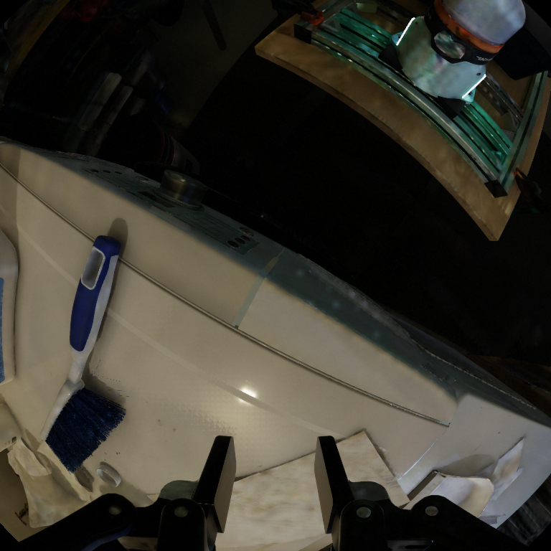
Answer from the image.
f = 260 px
The approach-axis offset between the TCP and the appliance panel @ column 324, row 326 is 3.2 in.
The gripper-frame move from the fingertips to the white bottle cap @ column 108, row 478 is 8.6 in left, 7.9 in down and 4.3 in forward.
The lateral correction needed for the surface at column 456, row 386 is to the right.
